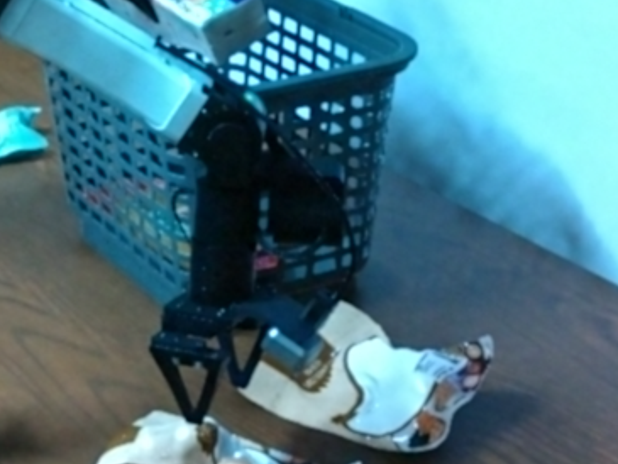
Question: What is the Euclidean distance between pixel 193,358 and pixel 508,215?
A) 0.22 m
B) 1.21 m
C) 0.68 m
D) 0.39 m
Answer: C

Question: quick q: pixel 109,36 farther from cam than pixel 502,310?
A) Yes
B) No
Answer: B

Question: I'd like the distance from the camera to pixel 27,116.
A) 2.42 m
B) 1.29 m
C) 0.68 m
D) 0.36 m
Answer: A

